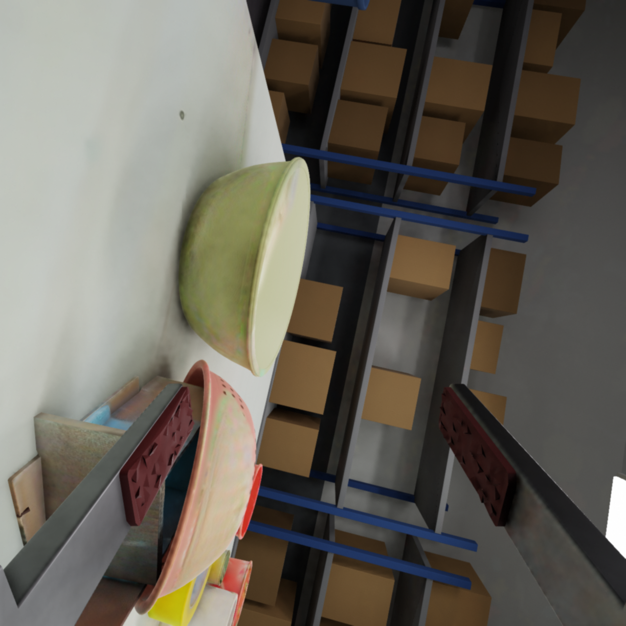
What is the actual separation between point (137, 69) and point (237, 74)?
8.49 inches

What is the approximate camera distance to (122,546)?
0.260 m

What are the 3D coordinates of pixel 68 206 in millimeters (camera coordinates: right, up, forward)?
(-166, 72, 226)

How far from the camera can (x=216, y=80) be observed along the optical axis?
386 mm

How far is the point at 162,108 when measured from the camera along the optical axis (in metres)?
0.301

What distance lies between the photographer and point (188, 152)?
35.9 centimetres

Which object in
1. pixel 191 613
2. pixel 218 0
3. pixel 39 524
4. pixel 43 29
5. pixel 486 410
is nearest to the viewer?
pixel 486 410

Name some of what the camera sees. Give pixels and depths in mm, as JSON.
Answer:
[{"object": "pink colander", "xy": [222, 440], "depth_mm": 294}]

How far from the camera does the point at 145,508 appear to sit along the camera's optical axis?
0.084 meters

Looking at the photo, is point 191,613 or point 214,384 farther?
point 191,613

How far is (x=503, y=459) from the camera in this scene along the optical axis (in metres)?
0.081

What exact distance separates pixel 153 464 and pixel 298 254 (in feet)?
1.604

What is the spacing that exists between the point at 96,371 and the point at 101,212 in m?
0.134

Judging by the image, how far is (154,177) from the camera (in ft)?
1.023

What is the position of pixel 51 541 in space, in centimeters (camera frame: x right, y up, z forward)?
(-4.7, -4.1, 6.0)

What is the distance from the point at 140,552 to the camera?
0.852 ft

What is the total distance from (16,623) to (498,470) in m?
0.095

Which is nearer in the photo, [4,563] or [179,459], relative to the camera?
[4,563]
